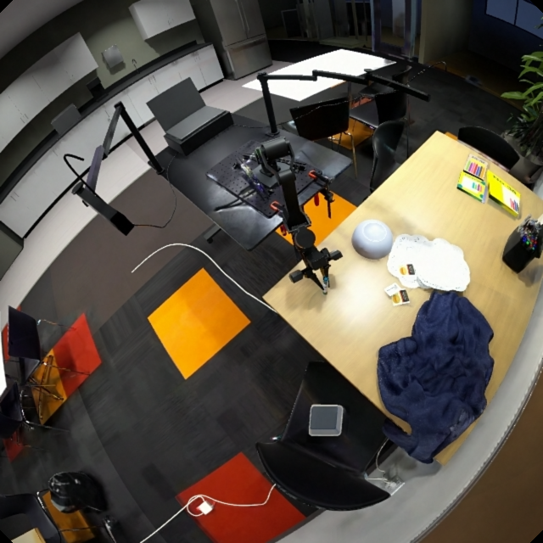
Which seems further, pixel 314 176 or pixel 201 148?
pixel 201 148

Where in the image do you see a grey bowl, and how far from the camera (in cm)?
[369,238], 90.4 cm

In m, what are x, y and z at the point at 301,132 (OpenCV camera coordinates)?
(0.217, -1.000, 1.670)

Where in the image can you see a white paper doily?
[405, 257]

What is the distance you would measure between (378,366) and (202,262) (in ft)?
5.24

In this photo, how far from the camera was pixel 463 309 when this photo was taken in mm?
741

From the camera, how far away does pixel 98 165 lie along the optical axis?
54.4 centimetres

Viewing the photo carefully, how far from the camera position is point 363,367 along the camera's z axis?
0.77 metres

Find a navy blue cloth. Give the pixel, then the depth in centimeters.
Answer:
(446, 368), 67.4 centimeters

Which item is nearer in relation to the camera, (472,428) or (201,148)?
(472,428)

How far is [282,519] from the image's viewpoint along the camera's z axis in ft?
3.42

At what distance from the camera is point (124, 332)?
1851 millimetres

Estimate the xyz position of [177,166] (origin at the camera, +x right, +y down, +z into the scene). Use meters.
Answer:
(-0.496, -0.555, 1.229)

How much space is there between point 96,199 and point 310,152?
0.93 m

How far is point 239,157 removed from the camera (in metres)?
1.08

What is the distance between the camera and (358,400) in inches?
38.04

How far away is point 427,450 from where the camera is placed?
56.2 centimetres

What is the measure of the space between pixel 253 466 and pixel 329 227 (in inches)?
68.84

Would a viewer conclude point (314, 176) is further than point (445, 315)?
Yes

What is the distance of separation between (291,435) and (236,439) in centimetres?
61.5
